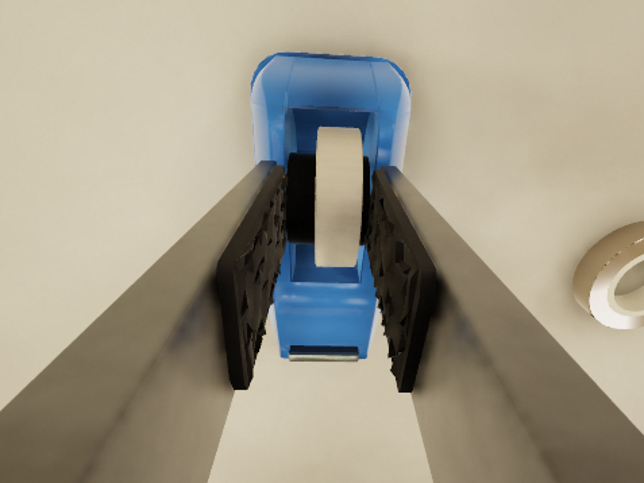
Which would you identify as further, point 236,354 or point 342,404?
point 342,404

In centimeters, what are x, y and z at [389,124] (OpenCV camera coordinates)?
(1.8, -3.1, 8.8)

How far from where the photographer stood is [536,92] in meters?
0.121

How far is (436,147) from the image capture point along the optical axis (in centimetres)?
13.0

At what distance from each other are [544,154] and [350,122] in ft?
0.269

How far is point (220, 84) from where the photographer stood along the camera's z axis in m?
0.123

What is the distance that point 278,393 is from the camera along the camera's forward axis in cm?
19.3

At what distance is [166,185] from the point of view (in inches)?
5.51

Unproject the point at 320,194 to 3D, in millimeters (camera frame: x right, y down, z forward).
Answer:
(0, -11, 83)

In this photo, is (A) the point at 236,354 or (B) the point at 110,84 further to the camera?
(B) the point at 110,84

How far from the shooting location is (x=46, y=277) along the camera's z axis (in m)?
0.160

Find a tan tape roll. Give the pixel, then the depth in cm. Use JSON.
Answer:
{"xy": [594, 281], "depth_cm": 14.1}

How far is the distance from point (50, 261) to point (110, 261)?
2.5 cm

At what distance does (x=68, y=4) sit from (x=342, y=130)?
99 mm

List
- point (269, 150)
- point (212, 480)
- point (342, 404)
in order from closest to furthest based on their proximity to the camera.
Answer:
point (269, 150)
point (342, 404)
point (212, 480)

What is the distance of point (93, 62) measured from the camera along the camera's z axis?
12.2 centimetres

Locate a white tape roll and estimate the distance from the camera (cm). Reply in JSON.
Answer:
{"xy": [331, 207], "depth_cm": 8.3}

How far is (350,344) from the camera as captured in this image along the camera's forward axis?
11.9 cm

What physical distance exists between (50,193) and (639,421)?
34.6cm
